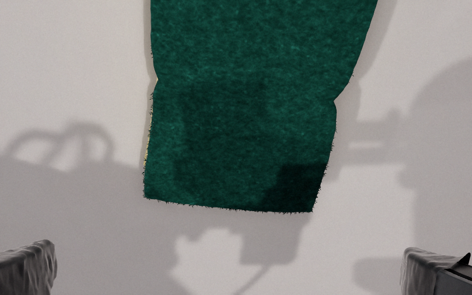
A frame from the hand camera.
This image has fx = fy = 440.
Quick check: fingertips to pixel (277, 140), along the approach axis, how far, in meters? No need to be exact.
Something like 0.05 m.
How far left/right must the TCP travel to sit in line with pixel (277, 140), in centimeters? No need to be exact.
Something like 2 cm to the right.
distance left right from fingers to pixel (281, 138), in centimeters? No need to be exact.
Should be 2 cm to the right.
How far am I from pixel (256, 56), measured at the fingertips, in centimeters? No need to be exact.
7 cm in a straight line.
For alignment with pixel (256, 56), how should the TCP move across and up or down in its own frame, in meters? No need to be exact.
It's 0.01 m to the right and 0.05 m up in the gripper's frame.
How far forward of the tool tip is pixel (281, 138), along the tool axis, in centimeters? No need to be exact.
Estimated 5 cm.
